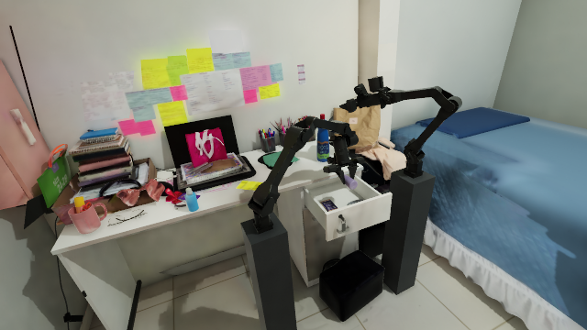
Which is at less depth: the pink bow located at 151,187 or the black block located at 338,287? pink bow
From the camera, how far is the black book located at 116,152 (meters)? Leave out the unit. 1.27
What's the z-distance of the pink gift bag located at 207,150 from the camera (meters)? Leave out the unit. 1.41
